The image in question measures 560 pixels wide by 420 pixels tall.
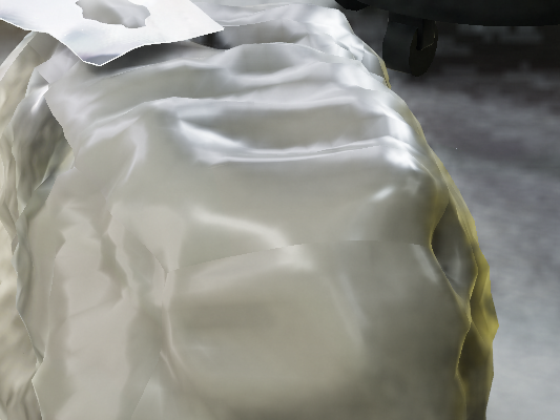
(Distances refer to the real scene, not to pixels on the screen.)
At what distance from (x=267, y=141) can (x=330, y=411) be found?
130mm

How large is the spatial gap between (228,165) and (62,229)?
0.082 meters

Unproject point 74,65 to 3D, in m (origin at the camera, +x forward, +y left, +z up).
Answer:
(1.213, 0.096, 0.067)

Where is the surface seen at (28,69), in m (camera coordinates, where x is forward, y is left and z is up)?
(1.264, 0.121, 0.068)

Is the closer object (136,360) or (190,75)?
(136,360)

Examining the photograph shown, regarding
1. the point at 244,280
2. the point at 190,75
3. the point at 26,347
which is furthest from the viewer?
the point at 26,347

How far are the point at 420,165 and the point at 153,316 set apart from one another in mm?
131

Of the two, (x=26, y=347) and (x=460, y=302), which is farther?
(x=26, y=347)

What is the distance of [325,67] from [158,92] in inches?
3.08

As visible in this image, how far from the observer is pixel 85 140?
113.9 centimetres

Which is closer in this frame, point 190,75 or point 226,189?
point 226,189

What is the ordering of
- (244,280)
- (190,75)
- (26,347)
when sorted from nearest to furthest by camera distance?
(244,280) → (190,75) → (26,347)

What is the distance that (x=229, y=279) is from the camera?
1.074 metres

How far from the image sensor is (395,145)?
1.124 m

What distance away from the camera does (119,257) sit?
1095mm

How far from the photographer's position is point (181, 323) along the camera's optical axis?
108.7cm

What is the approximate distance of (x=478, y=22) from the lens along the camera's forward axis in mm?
2509

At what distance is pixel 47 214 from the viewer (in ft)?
3.730

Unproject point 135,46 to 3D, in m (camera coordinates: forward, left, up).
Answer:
(1.197, 0.066, 0.075)

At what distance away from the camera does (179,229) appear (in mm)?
1083

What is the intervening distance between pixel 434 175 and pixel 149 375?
15.2 cm

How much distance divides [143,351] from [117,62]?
0.561 feet

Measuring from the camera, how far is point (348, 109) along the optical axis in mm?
1145
